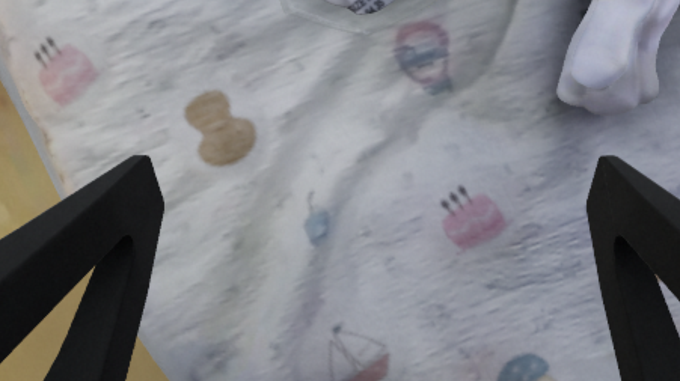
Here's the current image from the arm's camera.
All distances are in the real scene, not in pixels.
Q1. Let me check the distance from the spot at (x=33, y=220) to the spot at (x=115, y=238).
A1. 0.6 inches

Q2. What's the depth to the spot at (x=229, y=329)?
A2. 8.8 inches

Q3. Is the spot at (x=293, y=283) more in the foreground than the spot at (x=115, y=238)? Write 1 for yes and 0 for no.
A3. 0

Q4. depth from camera for the spot at (x=495, y=338)
A4. 8.8 inches

